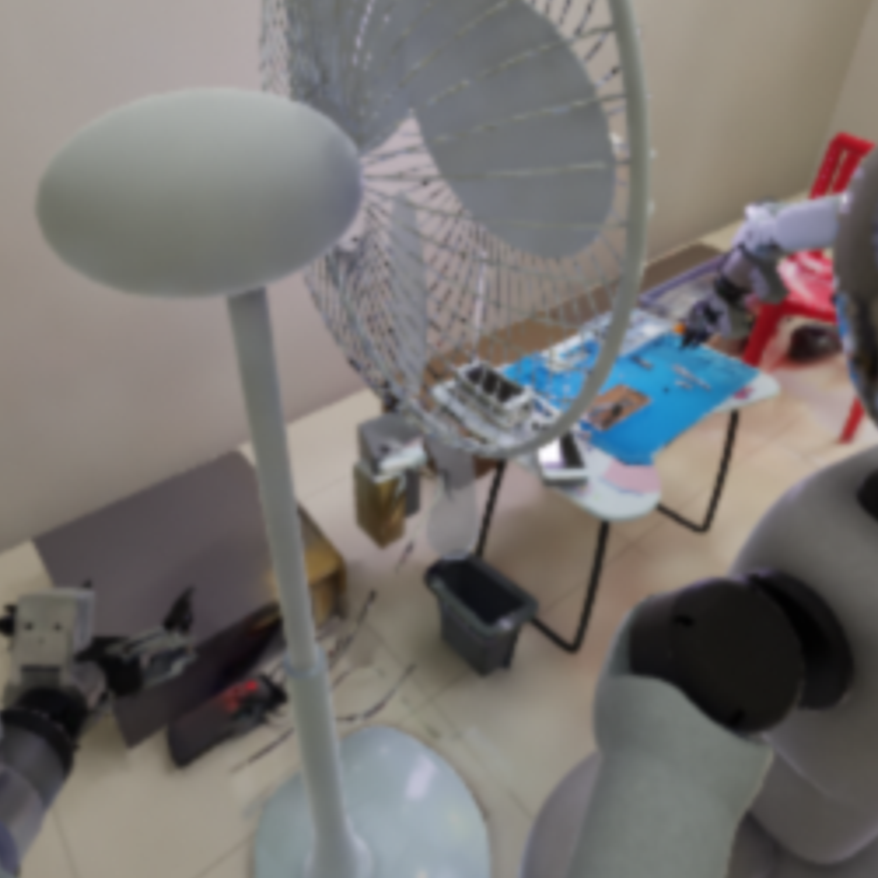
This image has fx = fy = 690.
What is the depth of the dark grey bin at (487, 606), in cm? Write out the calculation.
Actual size: about 21.1 cm
Edge pixels: (432, 563), (513, 645)
Size in the image = sqrt((513 - 432)^2 + (645 - 563)^2) = 115 px
Distance from the camera = focal length * actual size / size in the image = 690 * 21.1 / 115 = 126.6 cm
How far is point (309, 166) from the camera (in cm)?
39.8
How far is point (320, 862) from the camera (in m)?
0.924
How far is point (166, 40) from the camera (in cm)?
131.6
